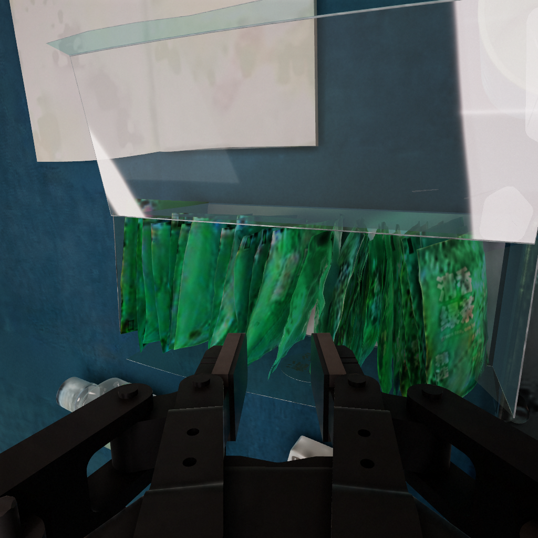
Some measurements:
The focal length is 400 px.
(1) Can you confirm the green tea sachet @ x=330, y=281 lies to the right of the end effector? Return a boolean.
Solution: True
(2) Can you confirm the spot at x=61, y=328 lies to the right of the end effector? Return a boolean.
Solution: False
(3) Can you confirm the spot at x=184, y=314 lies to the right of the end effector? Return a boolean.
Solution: False
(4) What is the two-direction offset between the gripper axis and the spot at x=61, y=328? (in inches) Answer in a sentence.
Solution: To line the gripper up with the spot at x=61, y=328 in its own frame, it should move 9.6 in to the left and 3.7 in down.
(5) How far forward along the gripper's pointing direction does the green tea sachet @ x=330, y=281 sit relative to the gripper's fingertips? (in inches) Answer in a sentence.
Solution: The approach-axis offset between the TCP and the green tea sachet @ x=330, y=281 is 3.7 in.
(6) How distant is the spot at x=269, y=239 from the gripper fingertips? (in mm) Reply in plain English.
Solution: Straight-line range from the fingertips to the spot at x=269, y=239: 108 mm.
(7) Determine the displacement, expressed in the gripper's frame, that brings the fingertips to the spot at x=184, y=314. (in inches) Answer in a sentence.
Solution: The fingertips will meet the spot at x=184, y=314 after a gripper-frame move of 2.6 in to the left, 0.9 in down and 4.9 in forward.
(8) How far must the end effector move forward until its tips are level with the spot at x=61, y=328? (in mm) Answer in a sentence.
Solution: For the fingertips to be even with the spot at x=61, y=328, the arm must advance 284 mm.
